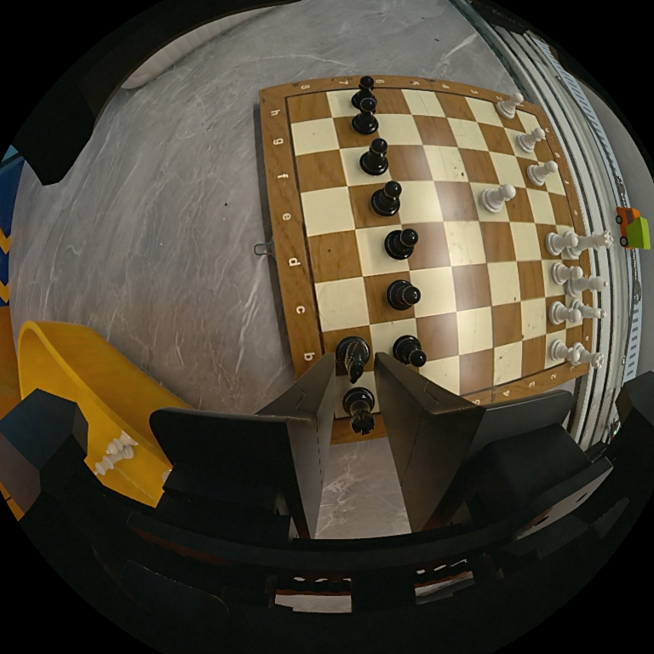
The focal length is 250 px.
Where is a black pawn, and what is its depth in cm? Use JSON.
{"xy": [406, 299], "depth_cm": 10.6}
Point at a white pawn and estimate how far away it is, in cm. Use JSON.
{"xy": [557, 268], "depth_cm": 11.6}
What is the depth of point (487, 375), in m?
0.13
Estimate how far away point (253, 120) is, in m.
0.13
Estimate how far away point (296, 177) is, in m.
0.12
